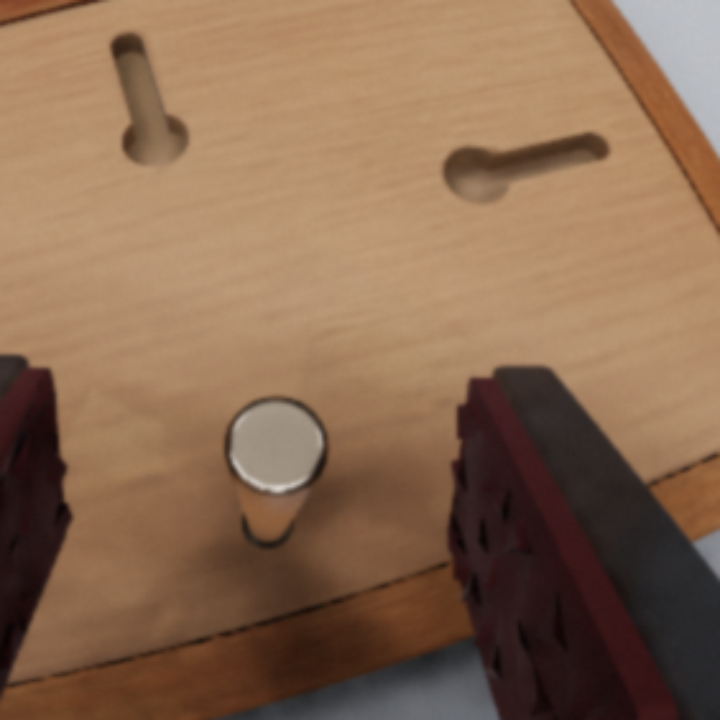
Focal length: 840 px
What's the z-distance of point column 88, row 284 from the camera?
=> About 10.7 centimeters.
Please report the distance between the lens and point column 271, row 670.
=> About 9.1 centimeters.
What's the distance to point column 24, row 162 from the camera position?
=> About 11.4 centimeters.
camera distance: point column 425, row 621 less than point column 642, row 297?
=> Yes.
